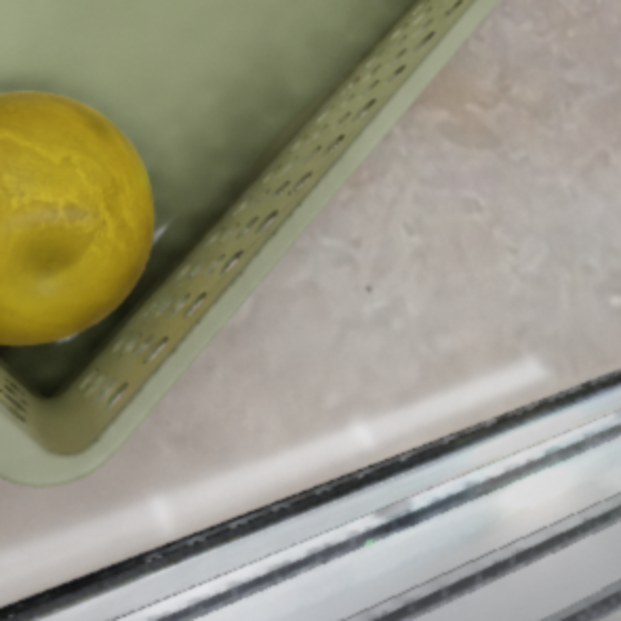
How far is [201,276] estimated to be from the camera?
8.60 inches

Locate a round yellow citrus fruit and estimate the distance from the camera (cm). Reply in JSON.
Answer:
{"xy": [22, 247], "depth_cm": 19.4}

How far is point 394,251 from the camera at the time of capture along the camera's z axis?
0.301 metres

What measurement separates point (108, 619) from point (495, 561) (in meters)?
0.150

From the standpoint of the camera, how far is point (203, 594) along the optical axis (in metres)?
0.279

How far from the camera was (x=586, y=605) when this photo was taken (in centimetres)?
33.5

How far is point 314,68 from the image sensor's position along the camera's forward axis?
0.939 feet

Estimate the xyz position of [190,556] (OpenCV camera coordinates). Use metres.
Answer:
(-0.041, 0.081, 0.269)

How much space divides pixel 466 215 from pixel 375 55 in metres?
0.075

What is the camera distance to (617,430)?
34.5cm

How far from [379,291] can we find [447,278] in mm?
29

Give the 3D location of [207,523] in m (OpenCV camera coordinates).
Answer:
(-0.036, 0.071, 0.271)

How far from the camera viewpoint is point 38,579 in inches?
9.85

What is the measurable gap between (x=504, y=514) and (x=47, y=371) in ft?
0.588

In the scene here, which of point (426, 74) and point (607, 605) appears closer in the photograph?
point (426, 74)

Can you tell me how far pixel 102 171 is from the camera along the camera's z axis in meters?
0.202
